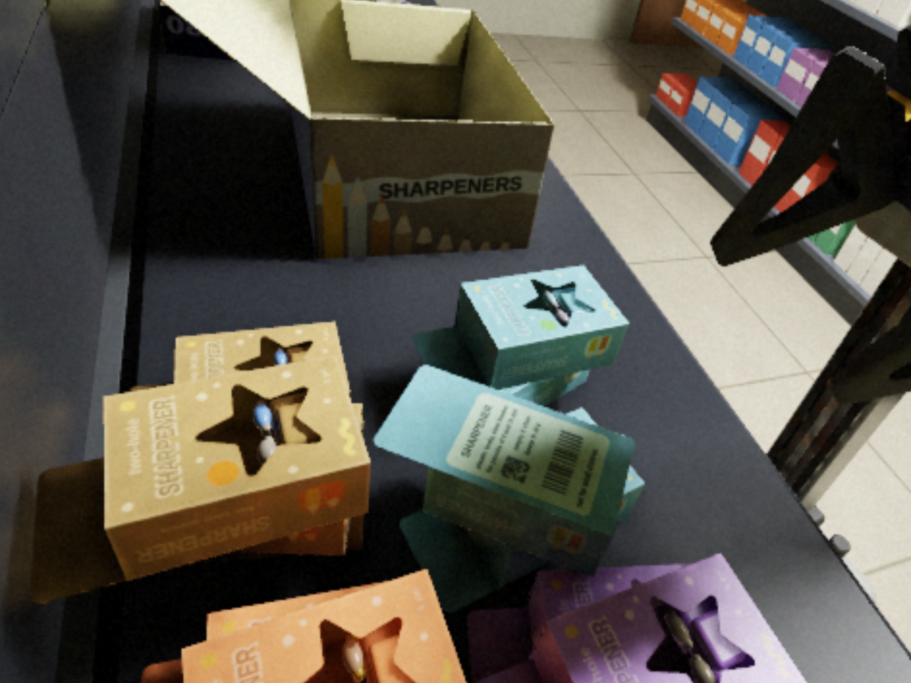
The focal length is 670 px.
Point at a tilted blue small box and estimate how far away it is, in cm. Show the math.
Location: (514, 469)
Opposite edges: (385, 420), (619, 510)
Size in pixels = sqrt((619 - 385)**2 + (510 - 420)**2) = 251 px
Actual size ~ 10.1 cm
Distance from the camera = focal length * actual size / size in pixels = 670 * 10.1 / 251 = 27.0 cm
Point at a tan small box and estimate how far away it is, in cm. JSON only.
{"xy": [203, 438], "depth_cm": 25.1}
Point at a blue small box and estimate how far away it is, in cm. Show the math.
Location: (502, 319)
Opposite edges: (415, 346), (623, 315)
Size in pixels = sqrt((623 - 415)**2 + (346 - 315)**2) = 210 px
Actual size ~ 11.2 cm
Distance from the camera = focal length * actual size / size in pixels = 670 * 11.2 / 210 = 35.7 cm
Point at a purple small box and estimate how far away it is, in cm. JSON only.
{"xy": [688, 647], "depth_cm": 23.1}
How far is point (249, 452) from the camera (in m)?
0.250
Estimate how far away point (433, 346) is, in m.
0.355
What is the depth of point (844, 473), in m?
1.808
